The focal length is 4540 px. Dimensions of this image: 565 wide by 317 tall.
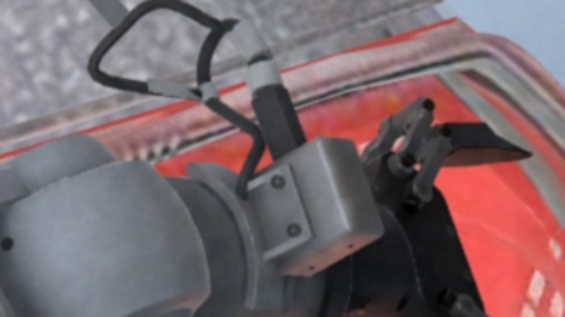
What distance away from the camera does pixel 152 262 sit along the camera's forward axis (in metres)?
1.662

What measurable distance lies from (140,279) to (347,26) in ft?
1.068

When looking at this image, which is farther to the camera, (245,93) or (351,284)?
(245,93)

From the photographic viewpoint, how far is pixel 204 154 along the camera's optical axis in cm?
197.3

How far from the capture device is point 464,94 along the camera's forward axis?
1972mm

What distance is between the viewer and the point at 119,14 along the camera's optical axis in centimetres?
174.6

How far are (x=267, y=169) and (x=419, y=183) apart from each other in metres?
0.134

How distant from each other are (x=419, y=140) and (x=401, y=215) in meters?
0.038

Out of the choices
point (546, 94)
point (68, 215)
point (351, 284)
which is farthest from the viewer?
point (546, 94)

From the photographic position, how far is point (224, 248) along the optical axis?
1.719 m

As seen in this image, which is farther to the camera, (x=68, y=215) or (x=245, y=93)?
(x=245, y=93)

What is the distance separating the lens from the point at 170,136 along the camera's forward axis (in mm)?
1945

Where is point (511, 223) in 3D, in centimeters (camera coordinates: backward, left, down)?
(-200.3, -10.1, 2.9)

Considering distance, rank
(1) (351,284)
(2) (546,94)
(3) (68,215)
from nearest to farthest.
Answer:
(3) (68,215), (1) (351,284), (2) (546,94)

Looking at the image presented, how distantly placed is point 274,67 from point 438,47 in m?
0.228

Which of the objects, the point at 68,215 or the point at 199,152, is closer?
the point at 68,215

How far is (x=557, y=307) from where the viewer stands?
2045mm

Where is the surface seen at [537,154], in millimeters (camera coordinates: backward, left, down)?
(-1963, -110, -2)

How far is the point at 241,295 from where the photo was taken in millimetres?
1714

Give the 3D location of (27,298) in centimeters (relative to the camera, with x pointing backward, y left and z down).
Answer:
(-165.6, 9.3, 5.1)

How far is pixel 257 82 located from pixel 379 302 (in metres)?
0.119

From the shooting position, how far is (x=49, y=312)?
5.429 ft

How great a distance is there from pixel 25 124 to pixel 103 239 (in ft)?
0.999
